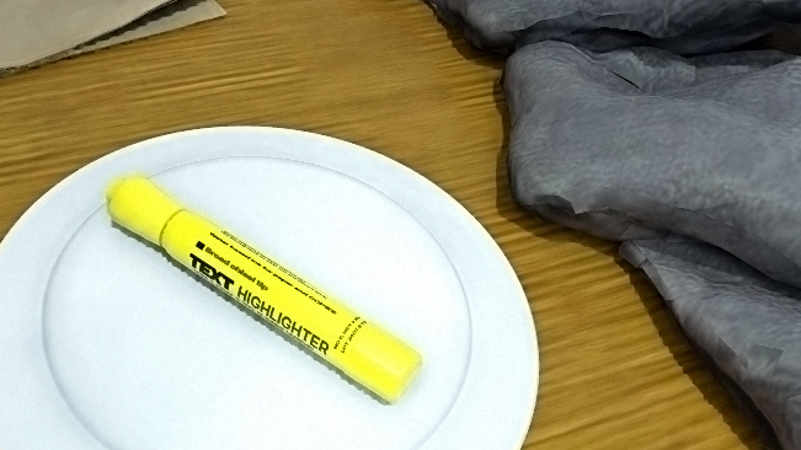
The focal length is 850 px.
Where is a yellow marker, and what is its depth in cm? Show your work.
Position in the image: (343, 339)
Edges: (169, 221), (411, 383)
Span in pixels = √((411 − 169)² + (383 − 221)²) = 291 px
Physical span ≈ 9.3 cm
Depth = focal length × physical span ÷ span in pixels = 850 × 9.3 ÷ 291 = 27.2 cm
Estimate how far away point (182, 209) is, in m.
0.284
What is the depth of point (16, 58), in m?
0.366
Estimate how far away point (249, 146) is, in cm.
34.0
